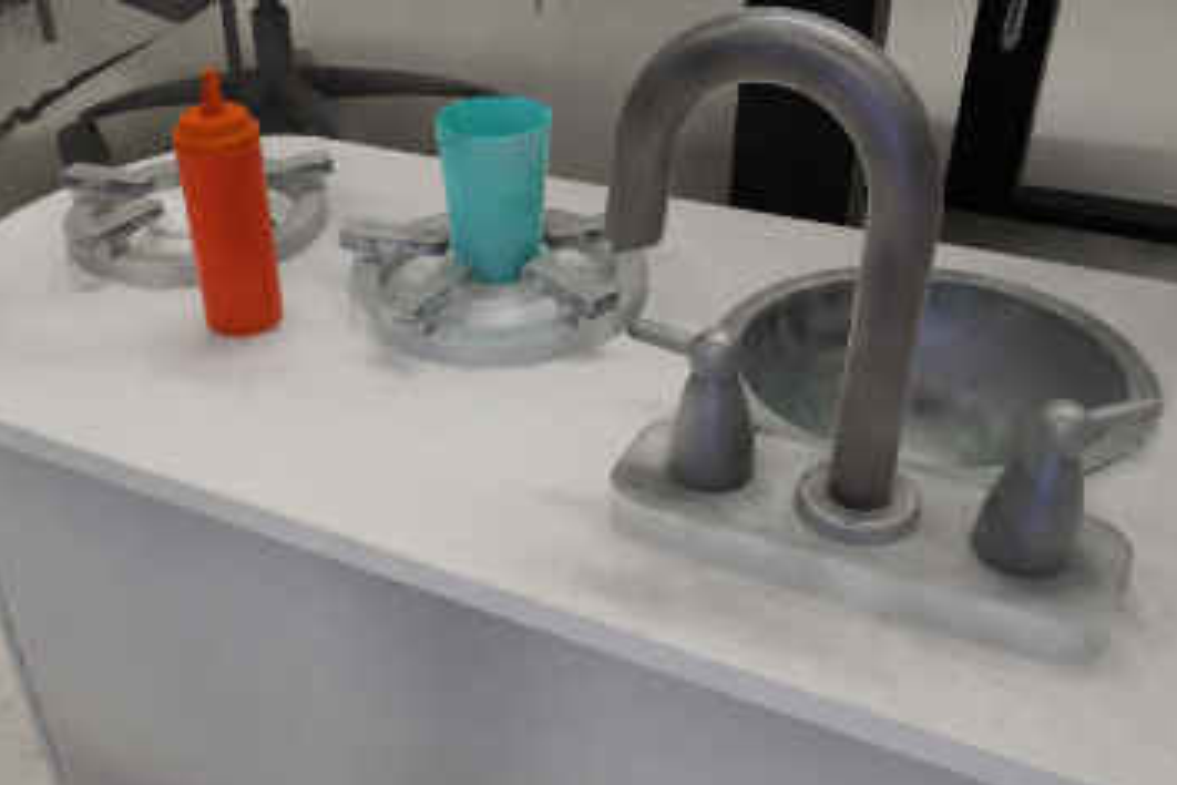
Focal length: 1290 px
The depth of the faucet handle @ (1052, 483) is three hundred sixty-five millimetres.
The depth of the teal cup is five hundred twenty-seven millimetres.
The depth of the faucet @ (912, 227) is three hundred forty-six millimetres.
The depth of the red ketchup bottle is five hundred twenty-five millimetres.
